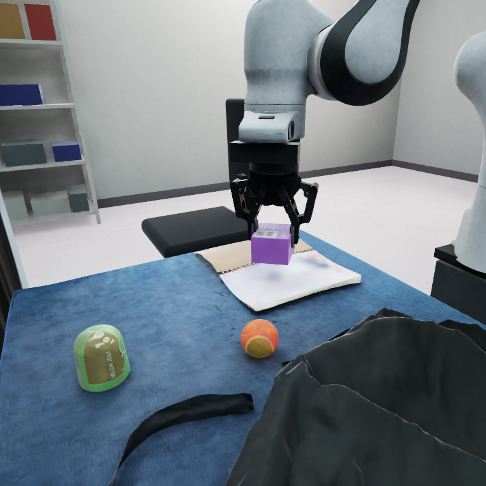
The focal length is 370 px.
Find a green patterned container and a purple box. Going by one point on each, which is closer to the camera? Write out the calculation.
Green patterned container: at (118, 365), depth ≈ 42.0 cm
Purple box: at (263, 250), depth ≈ 58.8 cm
Compare the depths: 42.0 < 58.8
Answer: green patterned container
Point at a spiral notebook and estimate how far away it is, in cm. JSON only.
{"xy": [321, 274], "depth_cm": 64.1}
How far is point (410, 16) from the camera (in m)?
0.41
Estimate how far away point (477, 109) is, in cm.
62.6
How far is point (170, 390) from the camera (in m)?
0.42
